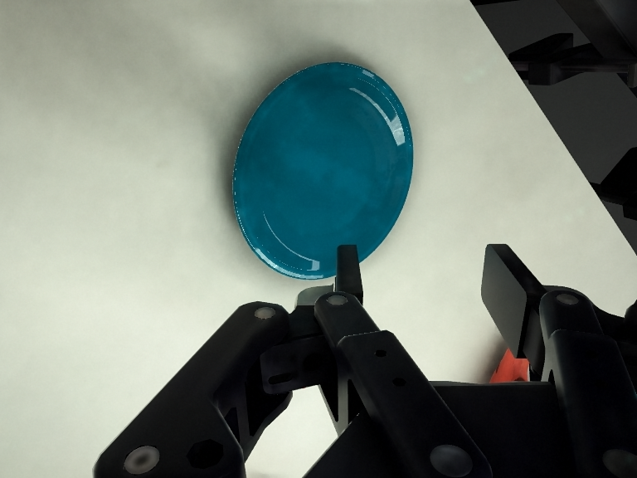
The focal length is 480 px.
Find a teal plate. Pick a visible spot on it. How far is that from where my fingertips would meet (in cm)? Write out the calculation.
Where the fingertips would meet: at (418, 266), depth ≈ 17.1 cm
Teal plate: at (333, 115), depth ≈ 21.7 cm
Ahead = object depth - fingertip depth = 21.7 - 17.1 = 4.6 cm
Right of the fingertips ≈ -2.8 cm
Down from the fingertips ≈ -6.5 cm
Distance = √(ahead² + right² + down²) = √(4.6² + (-2.8)² + (-6.5)²) = 8.4 cm
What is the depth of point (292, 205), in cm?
22.0
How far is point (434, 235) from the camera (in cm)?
28.0
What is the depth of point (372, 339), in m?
0.100
